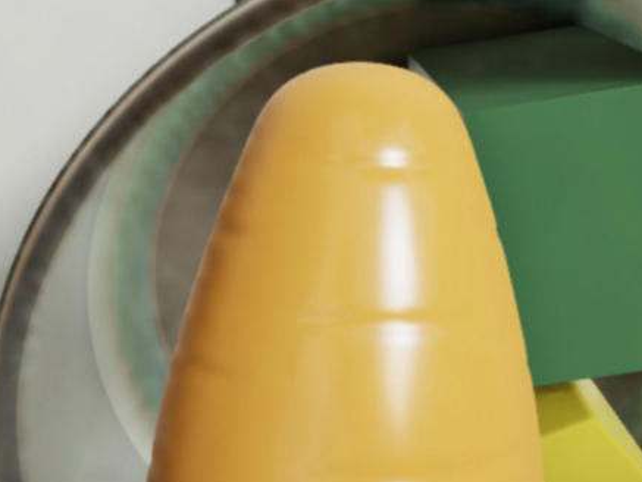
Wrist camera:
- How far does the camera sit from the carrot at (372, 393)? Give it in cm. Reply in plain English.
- The carrot at (372, 393) has a depth from the camera of 6.9 cm.
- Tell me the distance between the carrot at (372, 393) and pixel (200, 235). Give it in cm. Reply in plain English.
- Going straight from the carrot at (372, 393) to pixel (200, 235) covers 8.8 cm.
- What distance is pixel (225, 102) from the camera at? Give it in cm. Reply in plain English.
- Pixel (225, 102) appears at a camera distance of 14.5 cm.
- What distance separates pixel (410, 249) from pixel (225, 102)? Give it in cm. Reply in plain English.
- The distance of pixel (410, 249) from pixel (225, 102) is about 8.0 cm.
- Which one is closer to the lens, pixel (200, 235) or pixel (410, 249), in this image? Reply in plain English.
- Measured from the camera, the closer of pixel (200, 235) and pixel (410, 249) is pixel (410, 249).
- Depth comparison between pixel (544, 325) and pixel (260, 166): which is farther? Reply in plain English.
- Of pixel (544, 325) and pixel (260, 166), the more distant from the viewpoint is pixel (544, 325).
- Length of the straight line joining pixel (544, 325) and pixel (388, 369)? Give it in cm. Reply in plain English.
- The actual distance between pixel (544, 325) and pixel (388, 369) is close to 5.5 cm.
